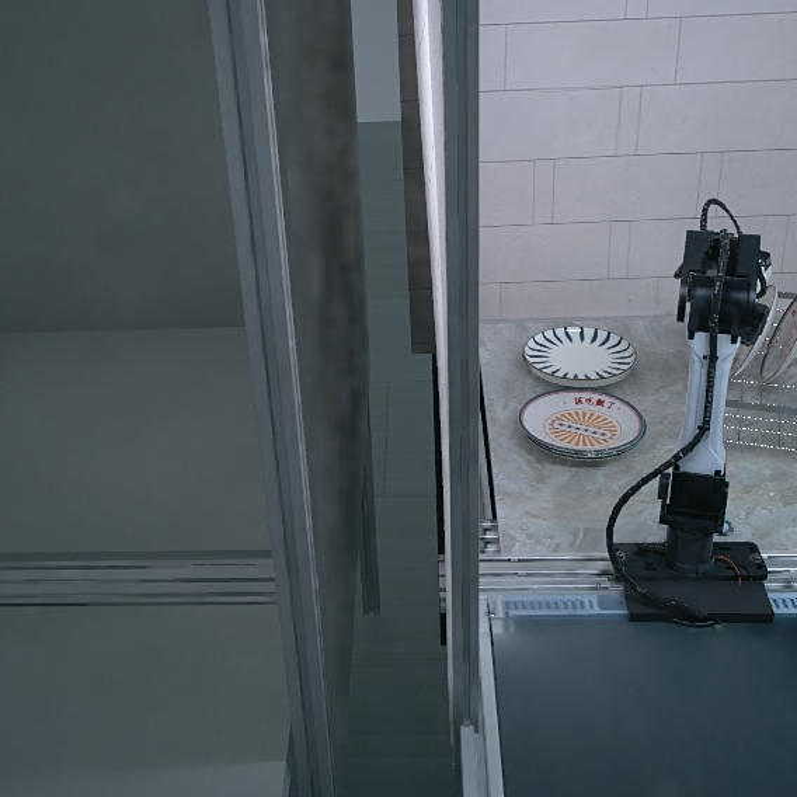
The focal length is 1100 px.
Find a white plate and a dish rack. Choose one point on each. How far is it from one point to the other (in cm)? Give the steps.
White plate: at (584, 344), depth: about 204.6 cm
Dish rack: at (744, 406), depth: about 167.5 cm
Gap in the image plane: about 19.0 cm
Depth gap = 204.6 - 167.5 = 37.1 cm
Distance = sqrt(gap in the image plane^2 + depth gap^2) = sqrt(19.0^2 + 37.1^2) = 41.7 cm
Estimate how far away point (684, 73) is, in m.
1.964
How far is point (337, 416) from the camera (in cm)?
143.7
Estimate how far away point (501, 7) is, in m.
1.913
